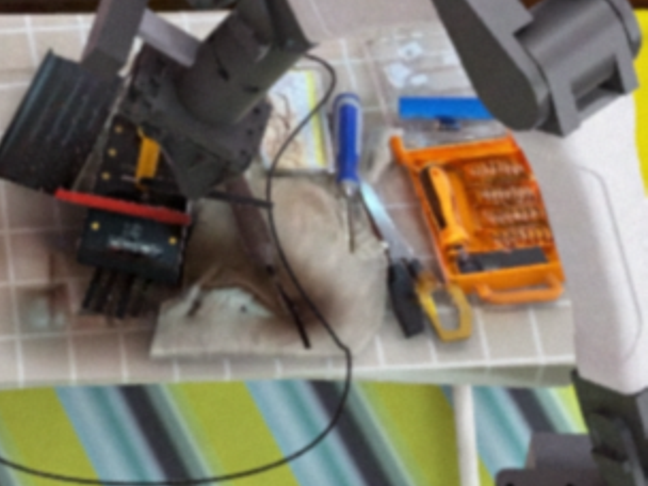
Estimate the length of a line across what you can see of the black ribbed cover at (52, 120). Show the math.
Actual size ≈ 6.4 cm
Opposite edges: (19, 105), (97, 141)
Apparent size = √((97 - 19)² + (141 - 105)²) = 86 px
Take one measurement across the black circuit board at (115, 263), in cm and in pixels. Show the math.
Actual size ≈ 7.3 cm
Opposite edges: (76, 256), (176, 276)
Apparent size = √((176 - 76)² + (276 - 256)²) = 102 px
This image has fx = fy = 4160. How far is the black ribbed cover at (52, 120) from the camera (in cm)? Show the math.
Distance from the camera = focal length × actual size / apparent size = 4160 × 6.4 / 86 = 309.6 cm
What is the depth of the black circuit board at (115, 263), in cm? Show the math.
Distance from the camera = focal length × actual size / apparent size = 4160 × 7.3 / 102 = 297.7 cm
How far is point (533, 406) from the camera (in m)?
3.197
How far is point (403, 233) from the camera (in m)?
3.025
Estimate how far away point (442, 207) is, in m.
3.014
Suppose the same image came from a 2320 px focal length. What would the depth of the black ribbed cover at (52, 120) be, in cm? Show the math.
Distance from the camera = focal length × actual size / apparent size = 2320 × 6.4 / 86 = 172.7 cm
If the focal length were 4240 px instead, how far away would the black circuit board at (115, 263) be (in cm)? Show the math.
Distance from the camera = focal length × actual size / apparent size = 4240 × 7.3 / 102 = 303.5 cm
